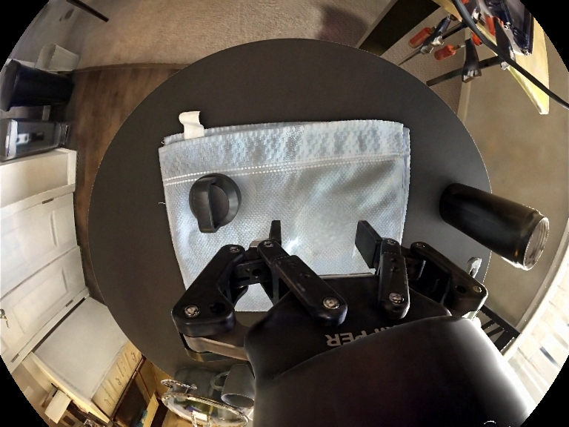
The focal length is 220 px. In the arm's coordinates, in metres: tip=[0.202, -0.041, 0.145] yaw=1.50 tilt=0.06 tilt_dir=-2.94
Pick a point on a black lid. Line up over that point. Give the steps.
Black lid: at (205, 204)
Going straight down, the gripper lands at: (301, 189)
Gap right in the picture ≈ -0.124 m
Gap up in the picture ≈ -0.006 m
Picture right, in the arm's axes = (cos(yaw), sin(yaw)) = (cos(1.50), sin(1.50)) = (0.071, 0.997)
Picture up, in the arm's axes = (-sin(yaw), cos(yaw)) = (-0.997, 0.071)
Move = gap right · picture right + gap up · picture up = -0.124 · (0.071, 0.997) + (-0.006) · (-0.997, 0.071) = (-0.003, -0.124) m
Goal = tip + move = (0.202, -0.041) + (-0.003, -0.124) = (0.199, -0.165) m
Length of the move = √((-0.003)² + (-0.124)²) = 0.124 m
Lined up before moving (within 0.02 m)? 0.124 ≥ 0.02, so no
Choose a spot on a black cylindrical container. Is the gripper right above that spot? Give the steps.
Black cylindrical container: at (501, 216)
Going straight down, the gripper lands at: (301, 189)
Gap right in the picture ≈ 0.269 m
Gap up in the picture ≈ 0.006 m (as if seen from straight overhead; perspective puts the point's pixel below the landing spot)
Picture right, in the arm's axes = (cos(yaw), sin(yaw)) = (cos(1.50), sin(1.50)) = (0.071, 0.997)
Picture up, in the arm's axes = (-sin(yaw), cos(yaw)) = (-0.997, 0.071)
Move = gap right · picture right + gap up · picture up = 0.269 · (0.071, 0.997) + 0.006 · (-0.997, 0.071) = (0.013, 0.269) m
Goal = tip + move = (0.202, -0.041) + (0.013, 0.269) = (0.215, 0.228) m
Length of the move = √(0.013² + 0.269²) = 0.269 m
Lined up (within 0.02 m)? 0.269 ≥ 0.02, so no
